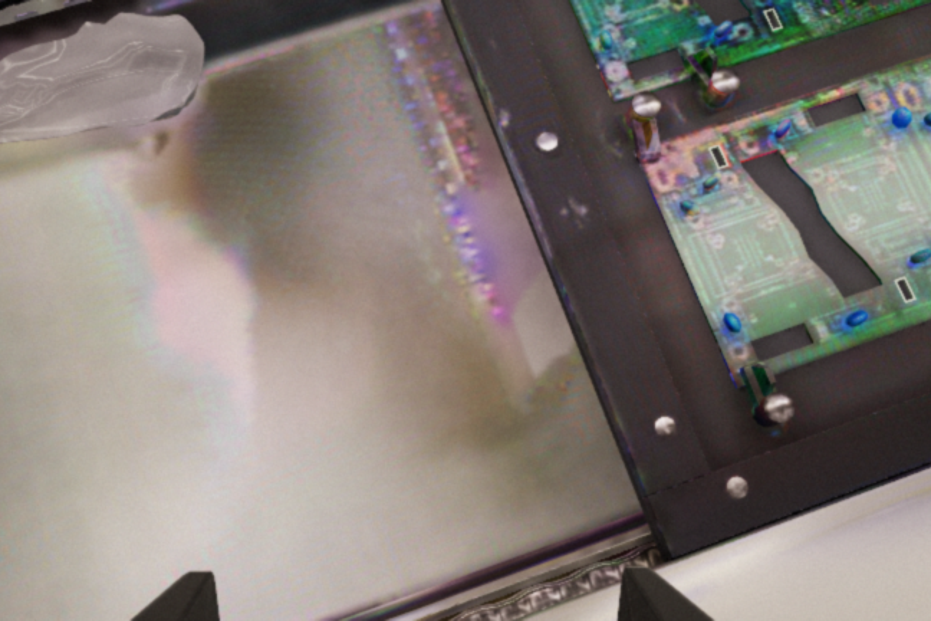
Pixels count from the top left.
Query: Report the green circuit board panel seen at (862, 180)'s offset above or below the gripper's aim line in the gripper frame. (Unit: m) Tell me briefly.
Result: You'd move 0.019 m down.
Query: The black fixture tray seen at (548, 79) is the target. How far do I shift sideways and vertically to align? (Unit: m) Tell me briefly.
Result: Move the gripper 0.045 m right and 0.009 m up.
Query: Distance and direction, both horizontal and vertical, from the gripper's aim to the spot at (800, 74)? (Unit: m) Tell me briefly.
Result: The offset is 0.130 m right and 0.010 m up.
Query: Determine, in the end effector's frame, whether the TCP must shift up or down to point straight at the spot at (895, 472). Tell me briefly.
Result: It's down.
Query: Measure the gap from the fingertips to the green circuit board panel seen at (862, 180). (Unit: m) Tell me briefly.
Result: About 0.260 m straight-line.
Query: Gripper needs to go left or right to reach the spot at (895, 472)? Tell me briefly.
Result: Right, as far as I can tell.
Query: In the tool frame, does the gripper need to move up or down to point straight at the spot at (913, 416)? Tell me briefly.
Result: It's down in the gripper's frame.
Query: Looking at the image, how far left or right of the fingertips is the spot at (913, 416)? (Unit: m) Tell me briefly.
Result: Around 0.148 m right.
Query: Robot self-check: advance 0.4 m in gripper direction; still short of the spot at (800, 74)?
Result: No.
